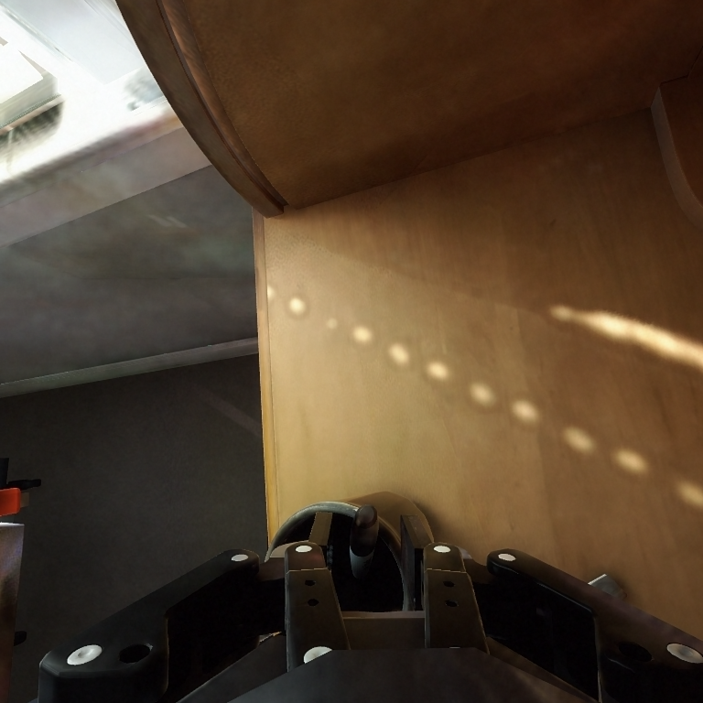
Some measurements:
**Question:** Range to the spot at column 107, row 644? Report lengths in centimeters.
**Answer:** approximately 8.5 cm

**Question:** Range to the spot at column 373, row 502? Report lengths in centimeters.
**Answer:** approximately 22.1 cm

**Question:** Range to the spot at column 502, row 625? Report lengths in centimeters.
**Answer:** approximately 12.0 cm

**Question:** Range to the spot at column 530, row 594? Report lengths in centimeters.
**Answer:** approximately 12.5 cm

**Question:** Range to the spot at column 529, row 666? Report lengths in centimeters.
**Answer:** approximately 8.3 cm

